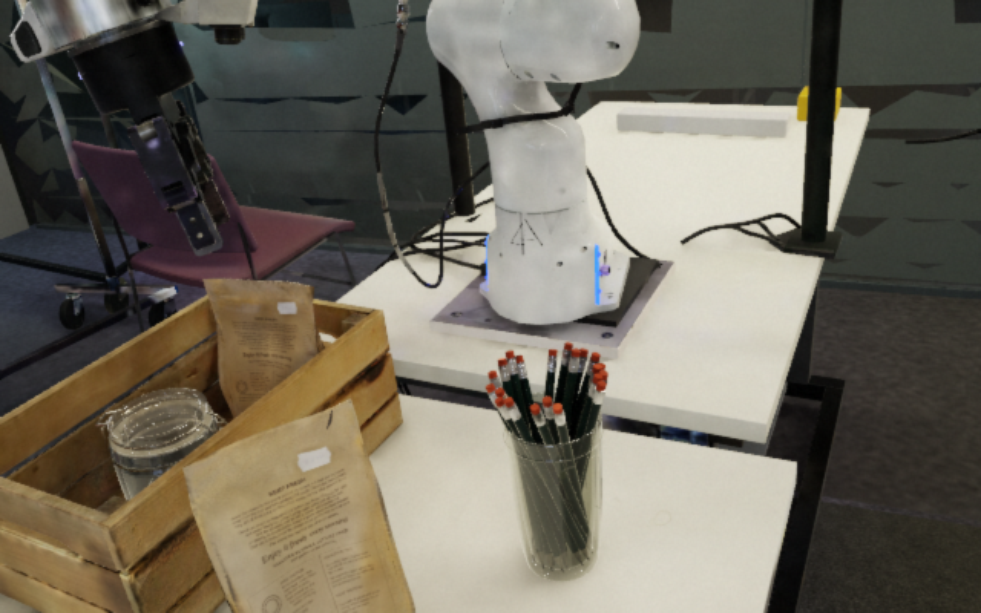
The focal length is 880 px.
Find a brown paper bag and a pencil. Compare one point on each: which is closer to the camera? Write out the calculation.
Brown paper bag: at (295, 521), depth ≈ 61.7 cm
Pencil: at (515, 390), depth ≈ 69.7 cm
Compare the depths: 61.7 < 69.7
Answer: brown paper bag
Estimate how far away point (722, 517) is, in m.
0.776
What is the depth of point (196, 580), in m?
0.707
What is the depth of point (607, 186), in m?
1.534
